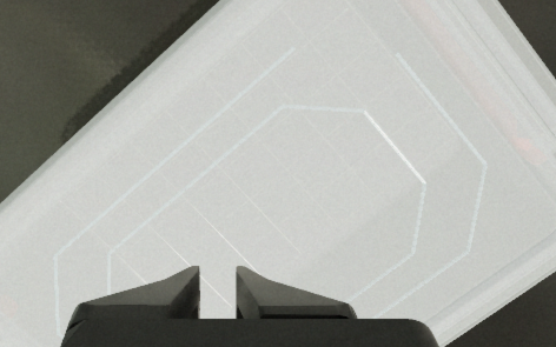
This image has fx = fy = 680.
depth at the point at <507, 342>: 362 mm
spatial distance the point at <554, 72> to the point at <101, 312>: 255 mm
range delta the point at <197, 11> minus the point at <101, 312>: 168 mm
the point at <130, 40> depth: 298 mm
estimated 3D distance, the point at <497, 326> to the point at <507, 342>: 12 mm
